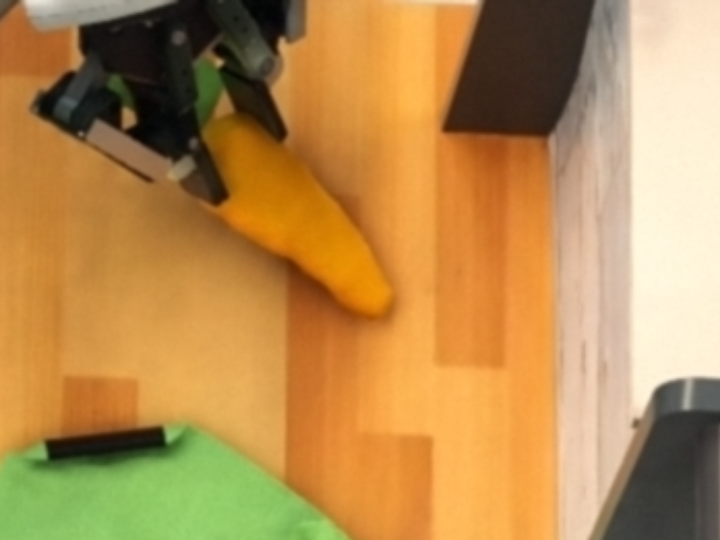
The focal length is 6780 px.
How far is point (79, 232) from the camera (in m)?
2.76
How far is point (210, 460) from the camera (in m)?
2.72
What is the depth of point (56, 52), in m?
2.79
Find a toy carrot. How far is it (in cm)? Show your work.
Pixel: (307, 222)
Edges: (242, 232), (310, 171)
Apparent size = sqrt((310 - 242)^2 + (232 - 171)^2) = 91 px
True size ≈ 3.7 cm
Depth = focal length * true size / apparent size = 6780 * 3.7 / 91 = 275.7 cm
